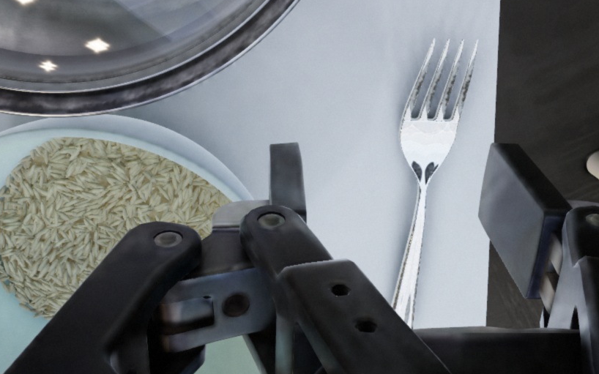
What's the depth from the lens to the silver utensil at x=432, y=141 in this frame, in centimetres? Around 30.6 centimetres.
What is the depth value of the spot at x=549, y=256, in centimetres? About 13.8 centimetres.
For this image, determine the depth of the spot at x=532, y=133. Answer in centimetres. Looks like 98.8 centimetres.
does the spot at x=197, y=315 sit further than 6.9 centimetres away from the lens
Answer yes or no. yes
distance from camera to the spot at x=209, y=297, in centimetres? About 12.3 centimetres.
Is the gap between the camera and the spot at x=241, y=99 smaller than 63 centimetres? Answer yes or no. yes
